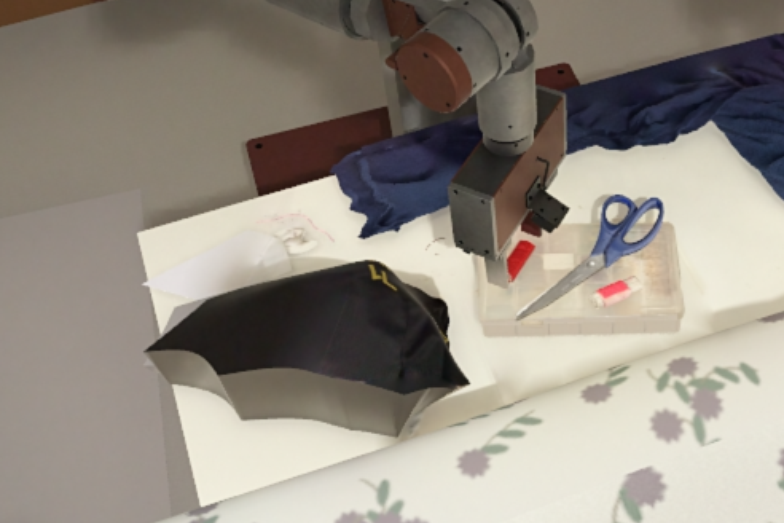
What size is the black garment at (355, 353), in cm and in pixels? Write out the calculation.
Physical size ≈ 25.5 cm
Edge pixels: (201, 388), (447, 333)
Size in the image = √((447 - 201)² + (388 - 333)²) = 252 px
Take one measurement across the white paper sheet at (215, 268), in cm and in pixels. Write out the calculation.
Physical size ≈ 14.0 cm
Edge pixels: (156, 288), (283, 246)
Size in the image = √((283 - 156)² + (288 - 246)²) = 134 px
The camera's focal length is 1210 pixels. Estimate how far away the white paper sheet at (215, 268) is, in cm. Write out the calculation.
Depth = focal length × physical size / size in the image = 1210 × 14.0 / 134 = 126.4 cm
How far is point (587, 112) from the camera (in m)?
1.398
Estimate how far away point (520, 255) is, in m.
1.226
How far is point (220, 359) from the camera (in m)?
1.111
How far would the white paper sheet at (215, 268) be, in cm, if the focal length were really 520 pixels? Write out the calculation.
Depth = focal length × physical size / size in the image = 520 × 14.0 / 134 = 54.3 cm
